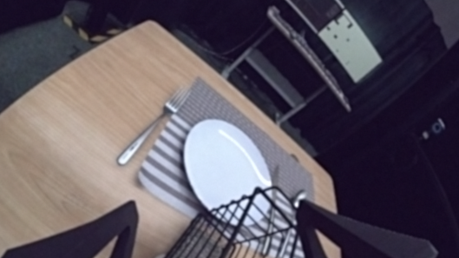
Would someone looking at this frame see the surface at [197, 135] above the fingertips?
yes
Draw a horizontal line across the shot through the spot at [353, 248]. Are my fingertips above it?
yes
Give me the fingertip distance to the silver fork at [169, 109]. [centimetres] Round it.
28
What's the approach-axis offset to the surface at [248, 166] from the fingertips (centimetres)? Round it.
28
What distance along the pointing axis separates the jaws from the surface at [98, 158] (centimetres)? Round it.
13
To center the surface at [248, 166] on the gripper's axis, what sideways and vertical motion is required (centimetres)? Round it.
7 to the right, then 14 down
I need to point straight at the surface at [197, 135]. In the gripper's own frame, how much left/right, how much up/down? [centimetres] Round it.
3 to the left, then 6 down
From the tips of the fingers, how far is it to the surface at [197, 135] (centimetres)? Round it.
26
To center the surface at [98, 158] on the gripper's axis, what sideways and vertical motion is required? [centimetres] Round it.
15 to the left, then 5 down
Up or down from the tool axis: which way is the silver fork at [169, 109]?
down
